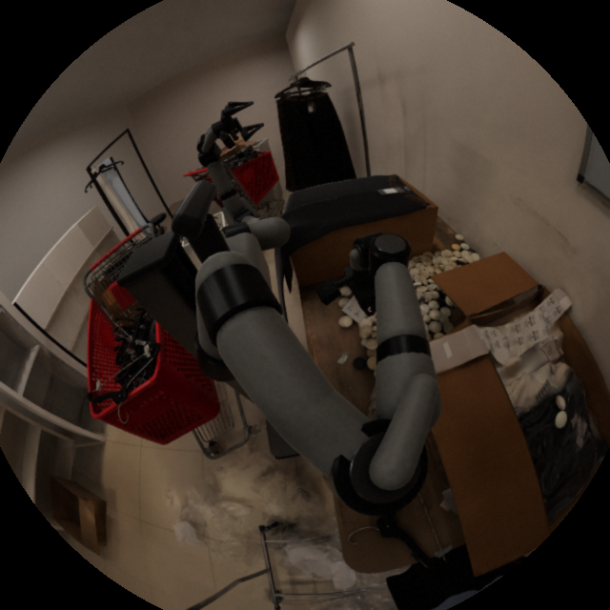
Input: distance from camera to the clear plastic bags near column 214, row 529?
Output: The picture puts the clear plastic bags near column 214, row 529 at a depth of 821 mm.
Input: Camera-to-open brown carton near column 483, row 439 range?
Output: The range from the camera to the open brown carton near column 483, row 439 is 312 mm.
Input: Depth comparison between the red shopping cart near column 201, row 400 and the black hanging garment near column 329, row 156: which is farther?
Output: When the red shopping cart near column 201, row 400 and the black hanging garment near column 329, row 156 are compared by camera distance, the farther is the black hanging garment.
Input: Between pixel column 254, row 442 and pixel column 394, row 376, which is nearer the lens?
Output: The nearer to the camera, of pixel column 394, row 376 and pixel column 254, row 442, is pixel column 394, row 376.
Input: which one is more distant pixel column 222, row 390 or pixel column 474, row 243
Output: Between pixel column 222, row 390 and pixel column 474, row 243, the object deeper in the scene is pixel column 222, row 390.
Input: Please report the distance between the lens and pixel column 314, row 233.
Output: In camera coordinates, pixel column 314, row 233 has a depth of 712 mm.
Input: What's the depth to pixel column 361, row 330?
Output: Pixel column 361, row 330 sits 692 mm from the camera.
